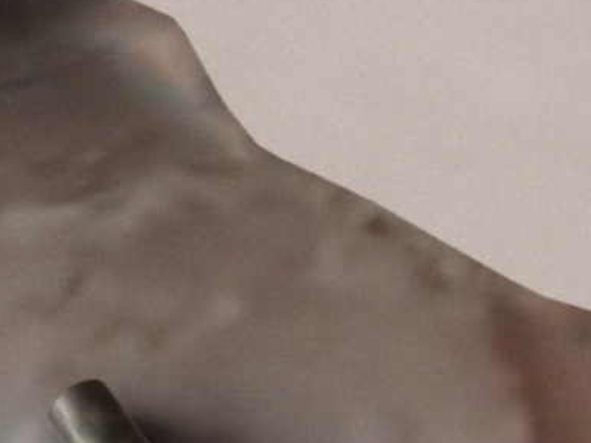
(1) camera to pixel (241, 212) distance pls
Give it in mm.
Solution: 236 millimetres
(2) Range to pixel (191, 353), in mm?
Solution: 211 millimetres
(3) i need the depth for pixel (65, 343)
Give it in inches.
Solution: 8.3 inches
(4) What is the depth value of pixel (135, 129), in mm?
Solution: 250 millimetres
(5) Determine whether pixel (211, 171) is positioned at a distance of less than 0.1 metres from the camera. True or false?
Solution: False
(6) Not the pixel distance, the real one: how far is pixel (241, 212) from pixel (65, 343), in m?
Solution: 0.046 metres
